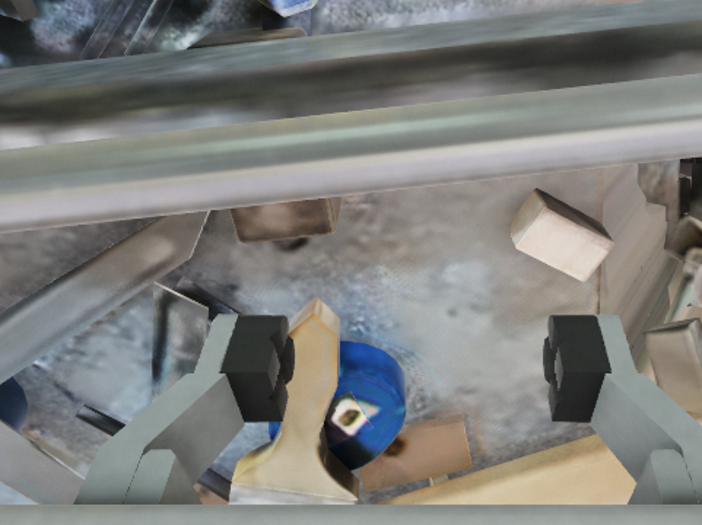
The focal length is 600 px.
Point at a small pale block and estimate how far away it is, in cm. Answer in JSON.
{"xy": [540, 236], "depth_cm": 26.9}
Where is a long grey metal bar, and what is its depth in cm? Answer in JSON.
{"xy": [656, 88], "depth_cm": 14.2}
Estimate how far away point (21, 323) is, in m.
0.27
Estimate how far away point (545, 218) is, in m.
0.26
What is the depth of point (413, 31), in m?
0.19
